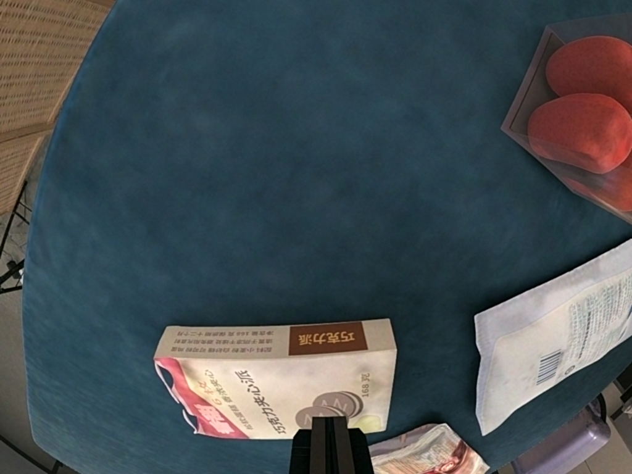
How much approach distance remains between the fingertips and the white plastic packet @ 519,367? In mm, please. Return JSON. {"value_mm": 94}
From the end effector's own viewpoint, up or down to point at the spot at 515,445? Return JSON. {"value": "down"}
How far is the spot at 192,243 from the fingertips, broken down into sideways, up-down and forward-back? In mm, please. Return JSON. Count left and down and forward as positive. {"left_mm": 80, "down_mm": -67, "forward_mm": 85}
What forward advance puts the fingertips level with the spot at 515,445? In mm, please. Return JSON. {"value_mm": 191}
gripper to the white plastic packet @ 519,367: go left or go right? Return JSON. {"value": "right"}
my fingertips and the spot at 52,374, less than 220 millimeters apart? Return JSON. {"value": false}
